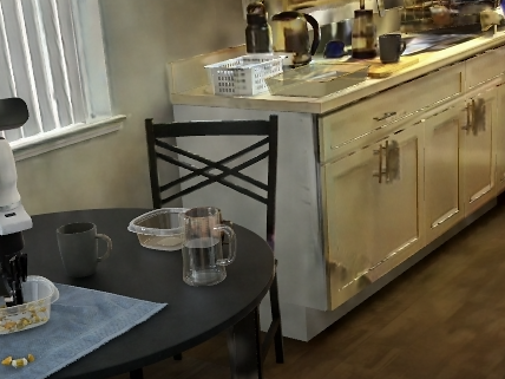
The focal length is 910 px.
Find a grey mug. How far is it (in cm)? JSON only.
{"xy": [85, 243], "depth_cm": 202.1}
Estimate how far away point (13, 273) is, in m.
1.808
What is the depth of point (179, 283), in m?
1.965
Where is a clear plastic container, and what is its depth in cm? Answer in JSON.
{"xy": [8, 321], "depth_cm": 175.8}
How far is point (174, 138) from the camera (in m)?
3.422
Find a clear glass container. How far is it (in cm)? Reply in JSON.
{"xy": [197, 268], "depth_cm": 192.7}
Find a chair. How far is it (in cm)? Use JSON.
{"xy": [178, 131], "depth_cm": 304.0}
